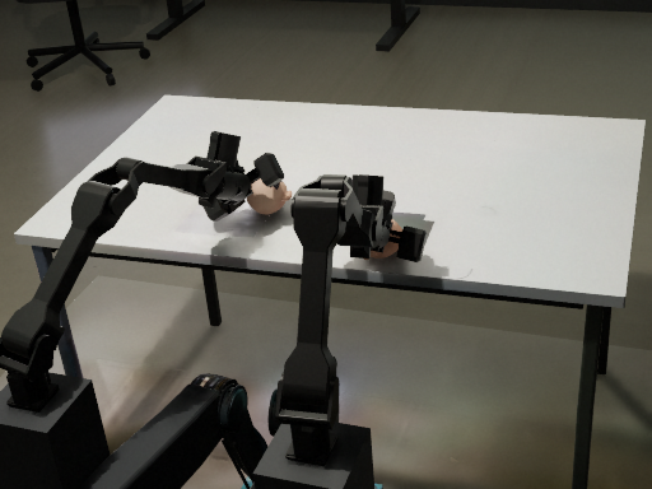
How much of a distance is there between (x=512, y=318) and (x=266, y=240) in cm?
120.2

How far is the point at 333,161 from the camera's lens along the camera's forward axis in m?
2.400

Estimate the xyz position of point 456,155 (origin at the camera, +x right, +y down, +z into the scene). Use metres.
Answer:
(0.304, -0.206, 2.374)

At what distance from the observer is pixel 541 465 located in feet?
8.295

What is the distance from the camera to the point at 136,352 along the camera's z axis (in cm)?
307.0

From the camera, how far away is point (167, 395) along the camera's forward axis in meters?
2.880

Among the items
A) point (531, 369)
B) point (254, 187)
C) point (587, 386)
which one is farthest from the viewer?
point (531, 369)

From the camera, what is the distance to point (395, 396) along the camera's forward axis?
9.182 feet

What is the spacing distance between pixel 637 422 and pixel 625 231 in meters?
0.806

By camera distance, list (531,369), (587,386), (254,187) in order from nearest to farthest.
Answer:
(587,386) < (254,187) < (531,369)

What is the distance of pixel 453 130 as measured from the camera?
2.494 metres

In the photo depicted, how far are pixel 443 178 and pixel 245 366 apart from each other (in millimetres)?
987

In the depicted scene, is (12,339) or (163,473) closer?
(12,339)

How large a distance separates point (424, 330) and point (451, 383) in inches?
10.42

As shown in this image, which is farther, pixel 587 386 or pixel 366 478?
pixel 587 386

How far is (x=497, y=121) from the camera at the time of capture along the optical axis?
99.20 inches

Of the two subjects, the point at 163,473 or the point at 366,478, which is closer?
the point at 366,478

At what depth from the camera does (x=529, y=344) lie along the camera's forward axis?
116.30 inches

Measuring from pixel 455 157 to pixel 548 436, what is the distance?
30.90 inches

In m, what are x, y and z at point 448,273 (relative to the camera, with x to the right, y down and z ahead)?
(0.234, 0.055, 1.946)

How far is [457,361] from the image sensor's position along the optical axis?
2.913m

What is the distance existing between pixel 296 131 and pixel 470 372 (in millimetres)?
858

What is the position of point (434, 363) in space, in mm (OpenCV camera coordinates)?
(311, 340, 2911)
